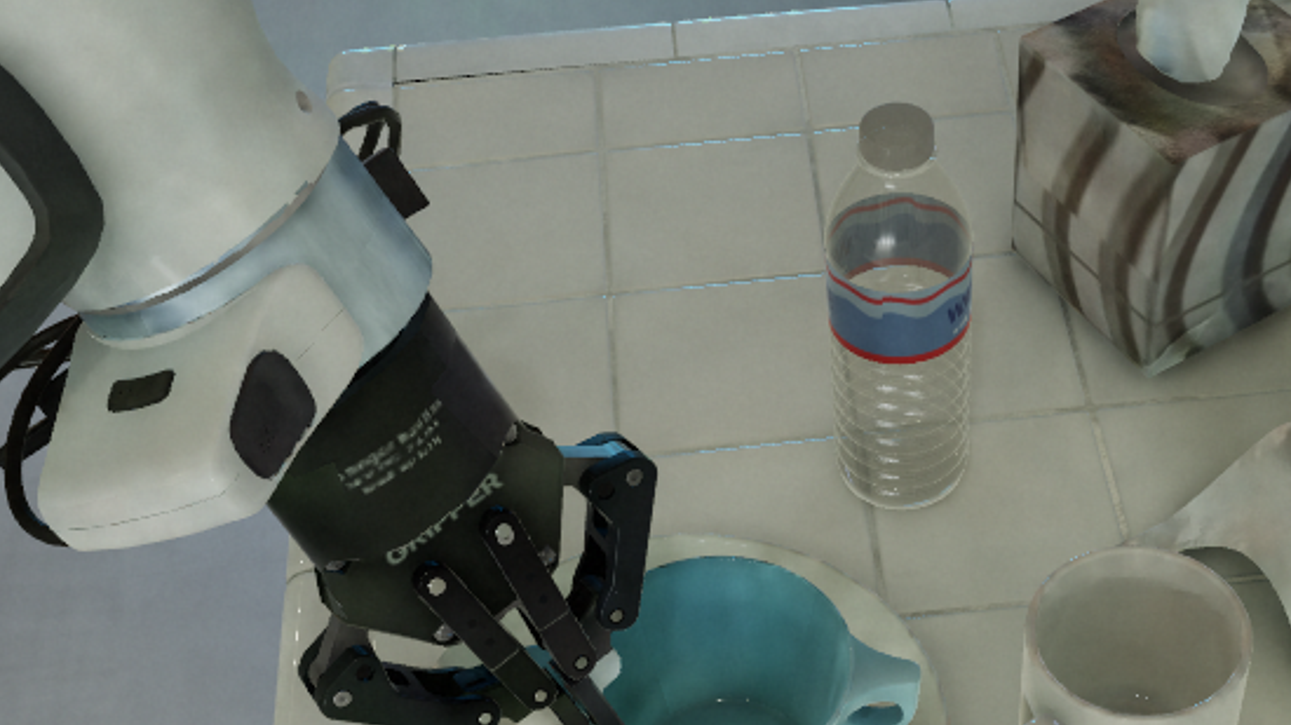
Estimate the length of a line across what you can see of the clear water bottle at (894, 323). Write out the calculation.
Real span ~ 5.9 cm
Edge pixels: (829, 323), (971, 323)
Apparent span = 971 - 829 = 142 px
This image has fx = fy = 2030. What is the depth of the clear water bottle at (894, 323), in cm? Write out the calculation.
Depth = focal length * real span / apparent span = 2030 * 5.9 / 142 = 84.3 cm
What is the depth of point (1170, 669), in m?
0.82
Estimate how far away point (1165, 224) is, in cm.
88.9
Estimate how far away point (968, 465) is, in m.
0.94
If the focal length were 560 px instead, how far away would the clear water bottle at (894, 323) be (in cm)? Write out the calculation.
Depth = focal length * real span / apparent span = 560 * 5.9 / 142 = 23.3 cm
